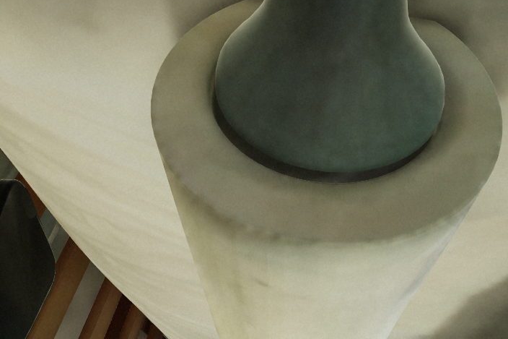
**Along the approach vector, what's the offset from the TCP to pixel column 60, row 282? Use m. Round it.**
0.20 m

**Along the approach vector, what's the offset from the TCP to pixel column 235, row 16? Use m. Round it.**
0.02 m

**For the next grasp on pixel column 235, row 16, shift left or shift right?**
Left

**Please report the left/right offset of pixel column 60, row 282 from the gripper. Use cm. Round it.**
Left 18 cm

